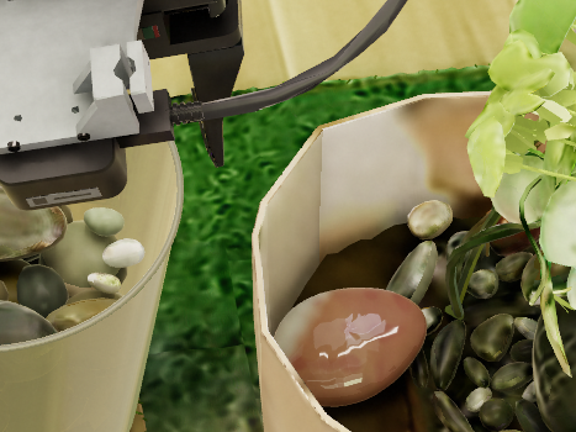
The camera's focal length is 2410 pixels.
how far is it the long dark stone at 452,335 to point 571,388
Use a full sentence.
The 3D distance between the long dark stone at 452,335 and point 571,388 comes to 6.2 centimetres.

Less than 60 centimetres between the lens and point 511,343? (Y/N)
N

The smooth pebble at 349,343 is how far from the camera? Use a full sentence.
The image puts the smooth pebble at 349,343 at a depth of 99.5 centimetres.

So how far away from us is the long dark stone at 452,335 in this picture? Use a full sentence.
The camera is separated from the long dark stone at 452,335 by 101.2 centimetres.

